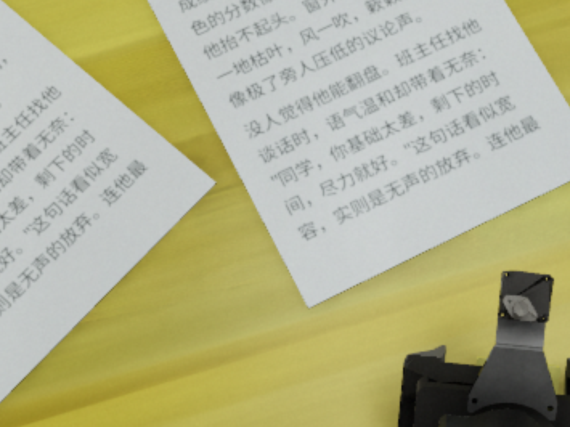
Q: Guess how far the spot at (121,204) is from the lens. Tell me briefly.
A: That's 1.113 m.
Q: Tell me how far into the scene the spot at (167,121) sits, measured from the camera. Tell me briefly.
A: Its depth is about 1.134 m.
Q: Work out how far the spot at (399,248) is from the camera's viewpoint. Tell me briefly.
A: Approximately 1.094 m.
